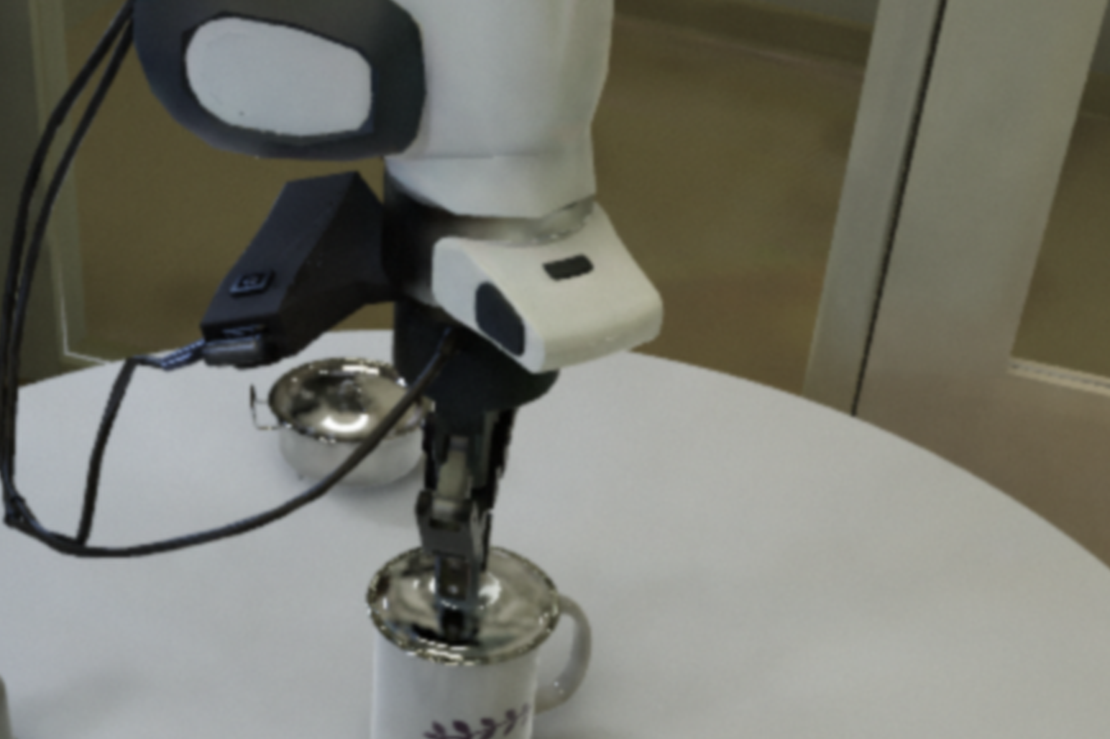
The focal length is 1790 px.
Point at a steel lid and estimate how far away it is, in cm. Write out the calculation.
Location: (402, 617)
Edges: (365, 604), (559, 604)
Span in pixels = 559 - 365 = 194 px
True span ≈ 9.5 cm
Distance from the camera = focal length · true span / span in pixels = 1790 · 9.5 / 194 = 87.7 cm
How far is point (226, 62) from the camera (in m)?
0.662
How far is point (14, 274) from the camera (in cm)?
81.3
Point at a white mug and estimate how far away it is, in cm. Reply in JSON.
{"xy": [448, 707], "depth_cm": 86.8}
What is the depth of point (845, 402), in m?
2.246
